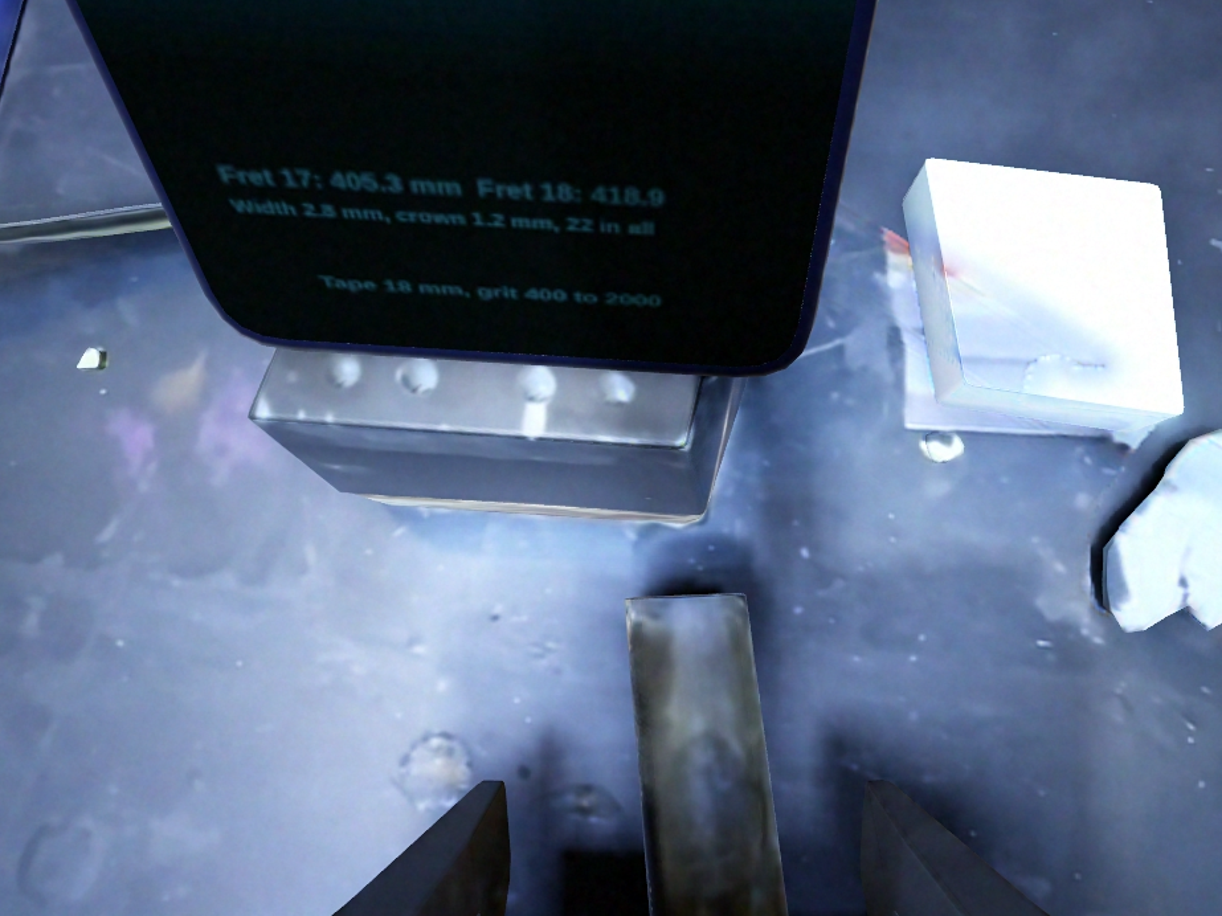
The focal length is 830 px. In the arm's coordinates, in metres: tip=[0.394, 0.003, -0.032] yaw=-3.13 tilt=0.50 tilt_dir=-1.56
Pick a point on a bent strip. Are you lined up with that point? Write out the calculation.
Bent strip: at (81, 223)
Where the gripper would land: (683, 805)
Offset right in the image ≈ -0.112 m
Offset up in the image ≈ 0.096 m
Image right, in the arm's axes = (cos(yaw), sin(yaw)) = (cos(-3.13), sin(-3.13)) = (-1.000, -0.012)
Image up, in the arm's axes = (-sin(yaw), cos(yaw)) = (0.012, -1.000)
Move = offset right * image right + offset up * image up = -0.112 * (-1.000, -0.012) + 0.096 * (0.012, -1.000) = (0.113, -0.095) m
Target = tip + move = (0.394, 0.003) + (0.113, -0.095) = (0.507, -0.092) m
Length of the move = sqrt(0.113^2 + (-0.095)^2) = 0.148 m
Lined up (within 0.02 m)? 0.148 >= 0.02, so no
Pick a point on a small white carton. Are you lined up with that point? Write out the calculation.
Small white carton: at (989, 279)
Where the gripper would land: (683, 805)
Offset right in the image ≈ 0.055 m
Offset up in the image ≈ 0.082 m
Image right, in the arm's axes = (cos(yaw), sin(yaw)) = (cos(-3.13), sin(-3.13)) = (-1.000, -0.012)
Image up, in the arm's axes = (-sin(yaw), cos(yaw)) = (0.012, -1.000)
Move = offset right * image right + offset up * image up = 0.055 * (-1.000, -0.012) + 0.082 * (0.012, -1.000) = (-0.054, -0.083) m
Target = tip + move = (0.394, 0.003) + (-0.054, -0.083) = (0.340, -0.080) m
Length of the move = sqrt((-0.054)^2 + (-0.083)^2) = 0.099 m
Lined up (within 0.02 m)? 0.099 >= 0.02, so no
